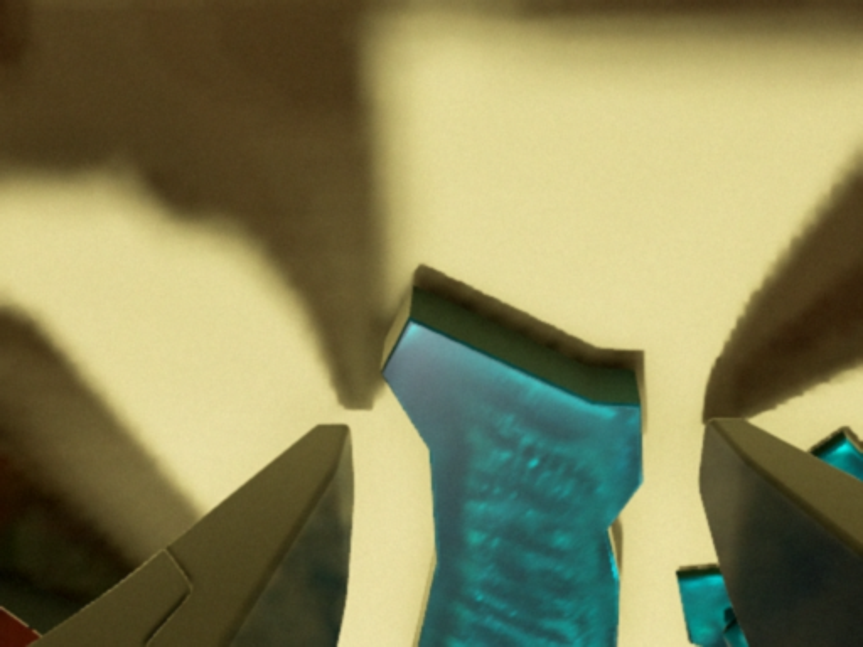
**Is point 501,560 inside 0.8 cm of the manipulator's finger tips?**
No

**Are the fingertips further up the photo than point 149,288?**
No.

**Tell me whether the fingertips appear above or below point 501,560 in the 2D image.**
The fingertips appear above point 501,560 in the 2D image.

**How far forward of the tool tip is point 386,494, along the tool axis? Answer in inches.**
Point 386,494: 0.5 in.

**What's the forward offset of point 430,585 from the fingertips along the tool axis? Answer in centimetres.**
0.9 cm along the approach axis.

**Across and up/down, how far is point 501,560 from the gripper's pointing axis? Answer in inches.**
You'd move 0.1 in left and 0.8 in down.

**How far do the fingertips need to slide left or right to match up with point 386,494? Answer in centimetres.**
1.8 cm left or so.

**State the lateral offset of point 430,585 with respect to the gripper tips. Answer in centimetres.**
It comes to 1.2 cm left.

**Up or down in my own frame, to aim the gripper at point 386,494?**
The gripper should go down.

